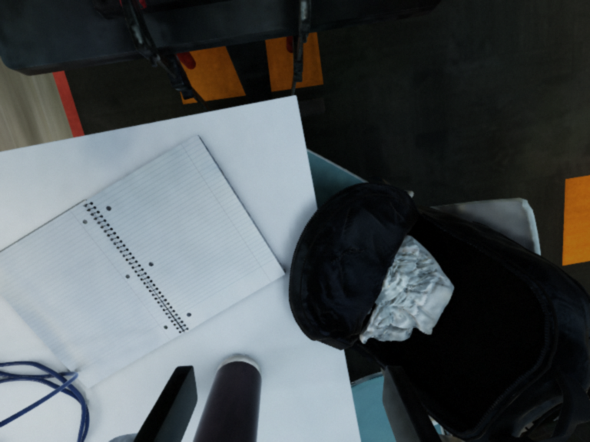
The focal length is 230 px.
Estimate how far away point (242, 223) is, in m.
0.375
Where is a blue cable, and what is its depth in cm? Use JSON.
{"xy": [10, 376], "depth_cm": 39.1}
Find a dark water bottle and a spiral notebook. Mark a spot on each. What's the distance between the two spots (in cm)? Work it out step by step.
Dark water bottle: pixel (227, 392), depth ≈ 34.1 cm
Spiral notebook: pixel (76, 282), depth ≈ 37.4 cm
Difference across the image ≈ 30.3 cm
Depth difference = 37.4 − 34.1 = 3.3 cm
Straight-line distance = √(difference across the image² + depth difference²) = √(30.3² + 3.3²) = 30.5 cm
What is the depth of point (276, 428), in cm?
45.3
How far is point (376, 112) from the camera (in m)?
1.057
